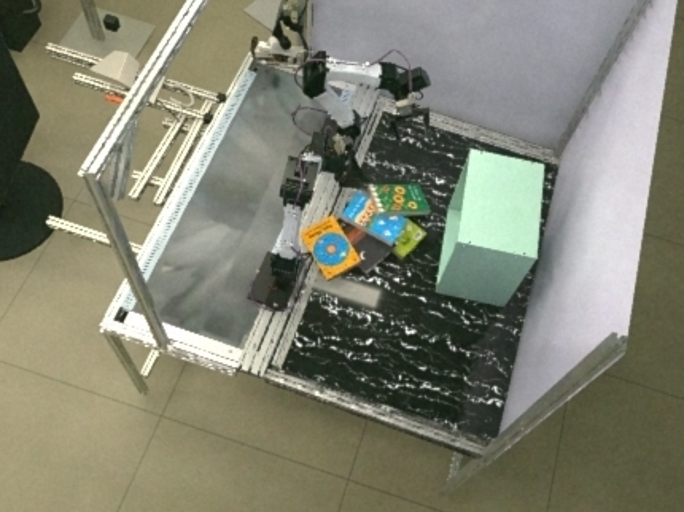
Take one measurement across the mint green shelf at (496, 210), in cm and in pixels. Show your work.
Actual size ≈ 48.5 cm
Endpoints: (478, 301), (507, 157)
Size in the image = √((507 − 478)² + (301 − 157)²) = 147 px
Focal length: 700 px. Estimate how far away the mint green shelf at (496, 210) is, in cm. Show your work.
Depth = focal length × actual size / size in the image = 700 × 48.5 / 147 = 231.0 cm
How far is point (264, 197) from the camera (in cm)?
247.2
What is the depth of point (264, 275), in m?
2.315
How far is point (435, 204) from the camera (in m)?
2.530
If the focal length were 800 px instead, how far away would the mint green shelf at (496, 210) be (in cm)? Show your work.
Depth = focal length × actual size / size in the image = 800 × 48.5 / 147 = 263.9 cm
